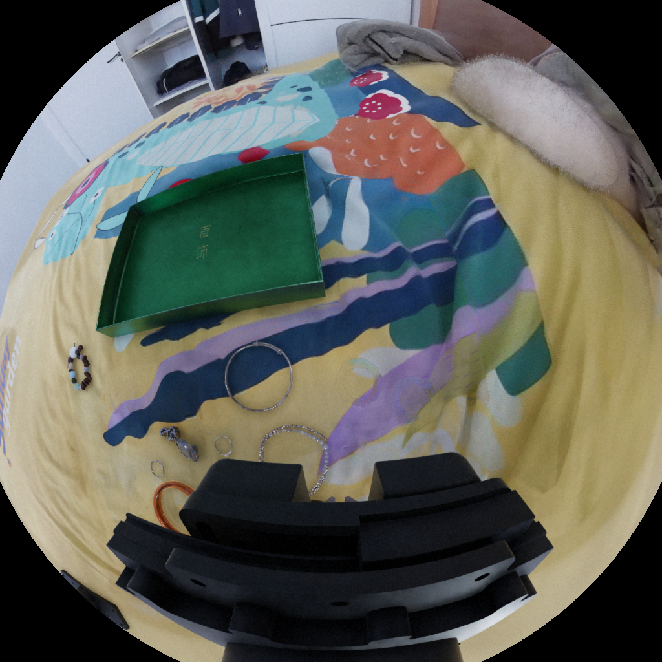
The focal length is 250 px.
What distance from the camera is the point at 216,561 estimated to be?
21mm

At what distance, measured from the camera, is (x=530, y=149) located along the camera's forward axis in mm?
188

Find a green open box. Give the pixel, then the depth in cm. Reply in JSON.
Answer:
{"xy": [253, 252], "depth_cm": 27.3}

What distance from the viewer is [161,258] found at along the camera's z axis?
279mm

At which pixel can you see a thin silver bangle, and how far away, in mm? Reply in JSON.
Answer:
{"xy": [279, 351], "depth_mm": 234}

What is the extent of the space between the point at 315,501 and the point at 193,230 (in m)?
0.354

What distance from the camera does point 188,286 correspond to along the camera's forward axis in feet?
0.864

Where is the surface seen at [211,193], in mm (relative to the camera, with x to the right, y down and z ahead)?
(-183, -209, 312)

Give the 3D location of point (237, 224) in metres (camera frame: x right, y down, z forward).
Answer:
(-0.120, -0.137, 0.288)

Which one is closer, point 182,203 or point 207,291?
point 207,291

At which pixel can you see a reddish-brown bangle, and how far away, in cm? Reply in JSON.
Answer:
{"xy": [161, 520], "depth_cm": 17.3}

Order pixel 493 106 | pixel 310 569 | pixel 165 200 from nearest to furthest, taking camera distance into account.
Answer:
pixel 310 569, pixel 493 106, pixel 165 200

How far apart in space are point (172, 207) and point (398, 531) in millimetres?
447

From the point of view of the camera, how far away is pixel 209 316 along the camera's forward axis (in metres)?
0.251

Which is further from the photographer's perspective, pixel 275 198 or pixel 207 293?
pixel 275 198

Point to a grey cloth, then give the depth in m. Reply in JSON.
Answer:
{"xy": [366, 55], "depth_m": 0.348}

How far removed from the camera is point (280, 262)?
26.7 cm

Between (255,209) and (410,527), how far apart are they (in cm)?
34.5

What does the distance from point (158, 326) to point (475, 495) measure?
31.7 centimetres

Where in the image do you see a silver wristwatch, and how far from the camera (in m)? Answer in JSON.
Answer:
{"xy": [185, 445], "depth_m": 0.191}

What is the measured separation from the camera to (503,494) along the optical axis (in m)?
0.030

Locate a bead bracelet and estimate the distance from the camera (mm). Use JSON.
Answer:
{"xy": [87, 379], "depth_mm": 225}

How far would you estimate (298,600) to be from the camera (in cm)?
1.8
